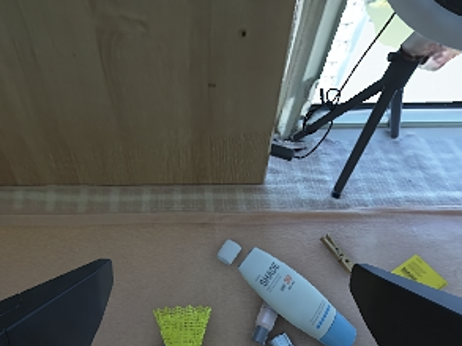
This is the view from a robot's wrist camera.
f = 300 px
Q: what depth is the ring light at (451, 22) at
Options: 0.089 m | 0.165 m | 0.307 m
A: 0.307 m
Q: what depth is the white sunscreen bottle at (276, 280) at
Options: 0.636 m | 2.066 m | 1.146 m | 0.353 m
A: 0.353 m
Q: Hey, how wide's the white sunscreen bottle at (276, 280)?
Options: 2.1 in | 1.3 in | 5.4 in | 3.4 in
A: 2.1 in
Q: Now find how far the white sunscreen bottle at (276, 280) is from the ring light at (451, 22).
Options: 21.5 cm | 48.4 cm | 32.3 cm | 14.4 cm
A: 32.3 cm
